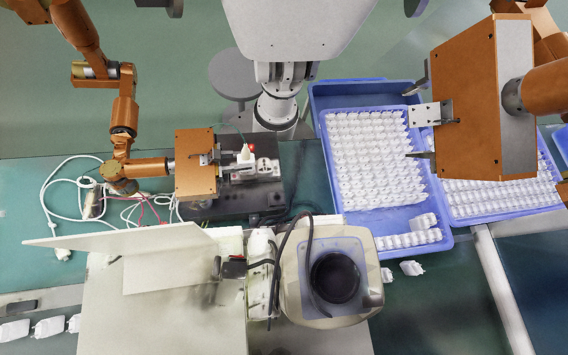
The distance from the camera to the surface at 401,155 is 866 mm.
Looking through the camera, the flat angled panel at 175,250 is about 537 mm away.
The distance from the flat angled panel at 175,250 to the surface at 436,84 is 519 mm.
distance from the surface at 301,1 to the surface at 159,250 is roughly 516 mm
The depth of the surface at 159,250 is 518 mm.
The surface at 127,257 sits 523 mm from the camera.
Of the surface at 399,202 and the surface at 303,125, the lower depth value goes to the surface at 399,202.
